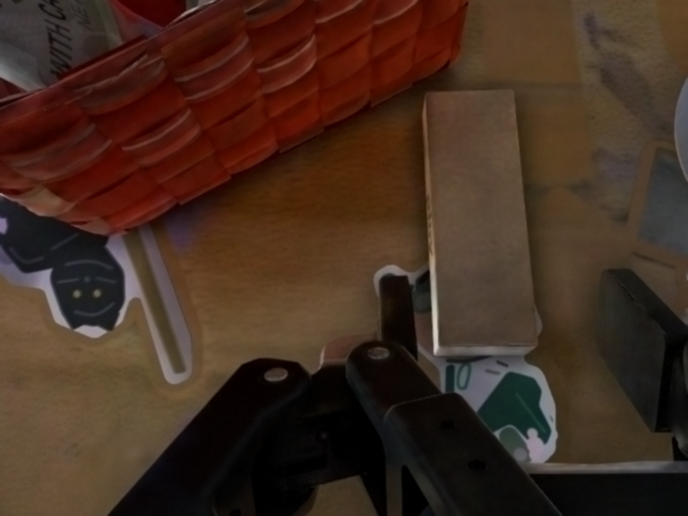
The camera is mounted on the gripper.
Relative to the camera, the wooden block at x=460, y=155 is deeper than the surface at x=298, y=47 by 4 centimeters.
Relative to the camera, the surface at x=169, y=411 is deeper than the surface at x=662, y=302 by 4 centimeters.
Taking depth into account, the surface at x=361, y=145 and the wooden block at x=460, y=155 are 3 centimeters apart.
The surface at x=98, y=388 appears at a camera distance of 18 centimeters.
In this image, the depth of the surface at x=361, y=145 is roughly 20 centimeters.
